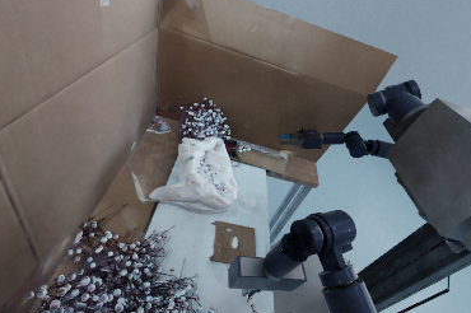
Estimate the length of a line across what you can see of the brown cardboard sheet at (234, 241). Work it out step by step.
Physical size ~ 14.6 cm
Edge pixels: (214, 241), (255, 243)
Size in the image = sqrt((255 - 214)**2 + (243 - 241)**2) = 41 px
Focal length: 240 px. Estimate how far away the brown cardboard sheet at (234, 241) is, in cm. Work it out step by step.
Distance from the camera = focal length * physical size / size in the image = 240 * 14.6 / 41 = 85.5 cm
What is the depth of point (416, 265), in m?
0.846
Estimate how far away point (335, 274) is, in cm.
39.3
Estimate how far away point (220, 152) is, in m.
0.976
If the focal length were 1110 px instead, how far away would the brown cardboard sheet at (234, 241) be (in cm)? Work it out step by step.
Distance from the camera = focal length * physical size / size in the image = 1110 * 14.6 / 41 = 395.3 cm
